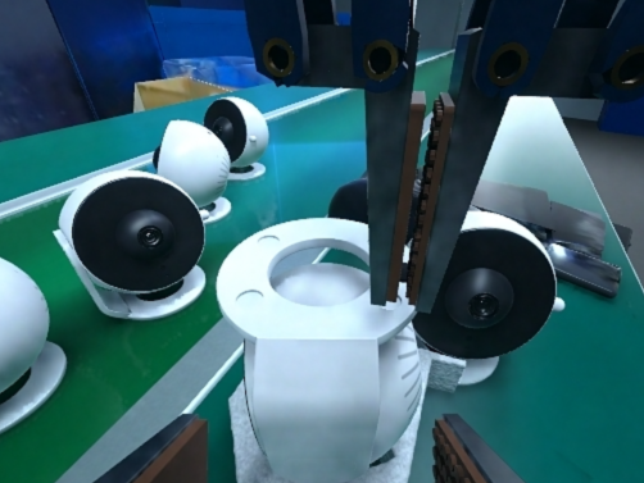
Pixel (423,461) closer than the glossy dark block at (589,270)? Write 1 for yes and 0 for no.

1

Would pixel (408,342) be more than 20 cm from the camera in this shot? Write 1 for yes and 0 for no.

0

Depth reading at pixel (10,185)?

About 56.2 cm.

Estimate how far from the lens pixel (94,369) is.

About 26.3 cm.

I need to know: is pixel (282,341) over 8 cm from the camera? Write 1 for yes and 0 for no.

1

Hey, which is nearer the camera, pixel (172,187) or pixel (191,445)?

Pixel (191,445).

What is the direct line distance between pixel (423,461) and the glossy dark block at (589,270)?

About 29.4 cm.

